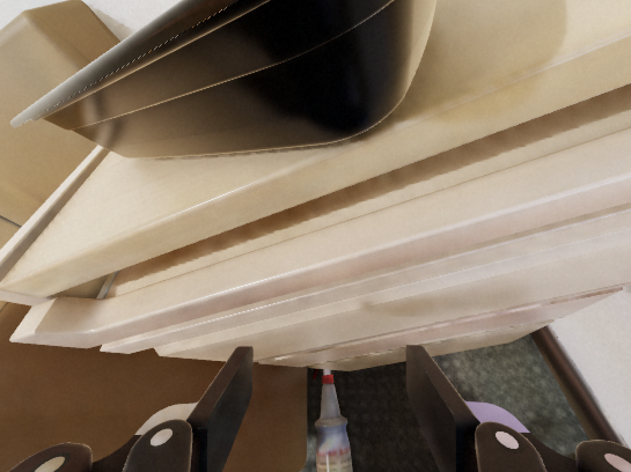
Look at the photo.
Input: sideways offset the drawer at x=566, y=304 vs gripper
In centimeters, please.
Output: 24.3 to the right
Input: Which way, and how far, should the hand shift sideways to be centered on the spot at pixel x=20, y=384, in centimeters?
Output: 24.4 to the left
Input: In tool terms, how much left/right and up/down until the tool tip points at the spot at pixel x=126, y=309, in centimeters?
Output: 11.1 to the left; 1.5 up
Input: What horizontal-and-vertical displacement aligns the gripper with the spot at pixel x=72, y=277, in centimeters?
Output: 12.9 to the left; 3.5 up
Input: How far in front of the end effector tip, along its axis, is the drawer at x=566, y=304, in centimeters?
Output: 12.6
Input: How far must I push the gripper forward so the fingertips line up with the spot at pixel x=126, y=309, in centimeters?
Output: 2.0
